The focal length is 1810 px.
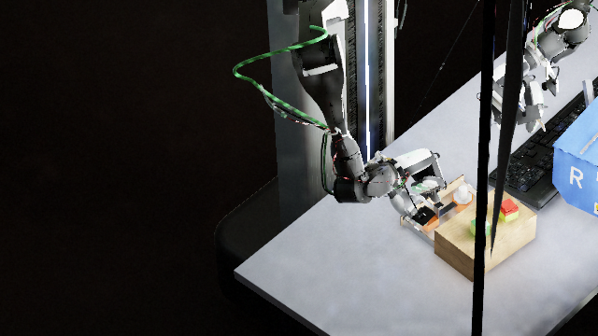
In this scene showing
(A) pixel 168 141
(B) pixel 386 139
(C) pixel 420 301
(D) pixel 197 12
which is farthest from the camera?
(D) pixel 197 12

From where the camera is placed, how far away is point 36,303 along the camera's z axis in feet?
15.412

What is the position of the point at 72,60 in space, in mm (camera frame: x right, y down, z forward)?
(-674, -321, 5383)

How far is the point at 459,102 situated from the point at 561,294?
1.992ft

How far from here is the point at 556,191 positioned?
3829 mm

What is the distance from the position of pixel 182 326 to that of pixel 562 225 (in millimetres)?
1222

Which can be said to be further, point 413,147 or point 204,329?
point 204,329

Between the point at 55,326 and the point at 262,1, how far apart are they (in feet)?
4.541

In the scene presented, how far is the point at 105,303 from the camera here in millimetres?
4688

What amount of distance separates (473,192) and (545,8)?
173.5cm

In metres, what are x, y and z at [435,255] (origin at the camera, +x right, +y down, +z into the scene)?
(0.283, 0.181, 3.743)

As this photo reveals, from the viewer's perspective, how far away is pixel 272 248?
12.389 ft

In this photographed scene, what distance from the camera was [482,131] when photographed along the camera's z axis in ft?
8.939

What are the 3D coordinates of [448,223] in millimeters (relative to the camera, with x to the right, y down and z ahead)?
(305, 114, 3709)

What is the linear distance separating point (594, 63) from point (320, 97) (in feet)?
3.105

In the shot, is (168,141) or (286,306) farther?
(168,141)

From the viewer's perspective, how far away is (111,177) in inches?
197.62

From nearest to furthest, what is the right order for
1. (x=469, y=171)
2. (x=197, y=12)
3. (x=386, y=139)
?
(x=469, y=171) < (x=386, y=139) < (x=197, y=12)

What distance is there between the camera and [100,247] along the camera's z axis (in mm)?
4831

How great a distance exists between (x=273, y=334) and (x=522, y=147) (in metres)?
0.973

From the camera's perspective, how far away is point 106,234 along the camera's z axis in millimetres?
4864

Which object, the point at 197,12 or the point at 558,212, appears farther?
the point at 197,12

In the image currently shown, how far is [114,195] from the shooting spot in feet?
16.304
